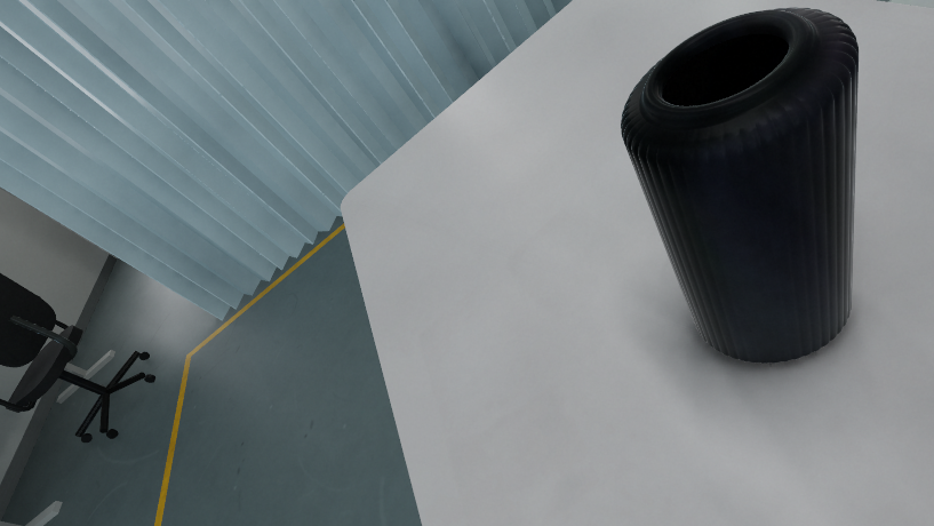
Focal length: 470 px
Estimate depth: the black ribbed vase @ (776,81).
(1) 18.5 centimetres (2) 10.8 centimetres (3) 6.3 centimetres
(1) 18.5 centimetres
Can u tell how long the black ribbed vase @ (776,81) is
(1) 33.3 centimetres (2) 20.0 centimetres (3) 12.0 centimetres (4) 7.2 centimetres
(2) 20.0 centimetres
